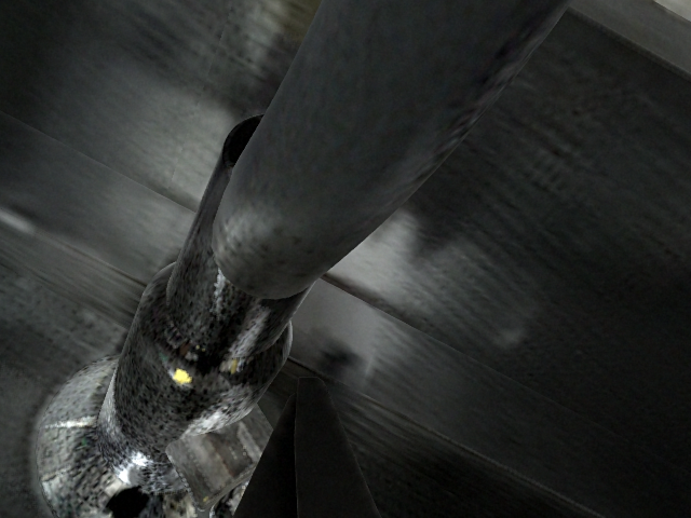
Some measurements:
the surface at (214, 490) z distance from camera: 0.141m
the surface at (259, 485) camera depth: 0.082m
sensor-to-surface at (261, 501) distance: 0.079m
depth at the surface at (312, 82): 0.075m
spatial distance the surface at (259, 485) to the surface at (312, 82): 0.042m
